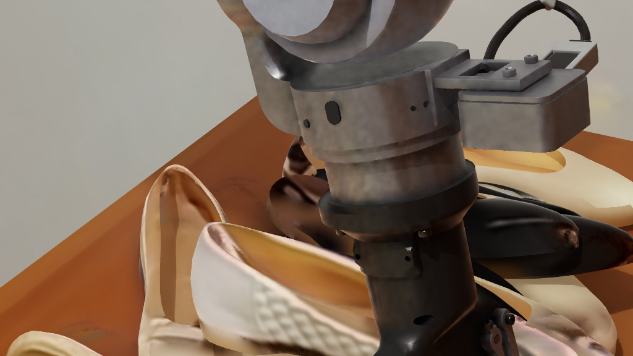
Compute the depth of the point at (321, 156) in camera coordinates. In cm, please. Digits only.
=> 51.9
the depth at the point at (349, 272), in cm? Digits only.
=> 75.5
Is it the case that the point at (474, 220) is closer to the camera than the point at (407, 346)? Answer yes or no.
=> No.
How far is the point at (321, 156) to the point at (407, 346), in cm? Digits only.
=> 9.4
What is the Euclidean distance between the point at (474, 220) and the point at (349, 272), in cm? Digits only.
=> 11.4
What's the additional depth of the point at (62, 345) compared with the point at (294, 133), in cm? Digits only.
=> 26.4
Give me the depth of the point at (513, 227). In cm, please. Digits only.
=> 81.2
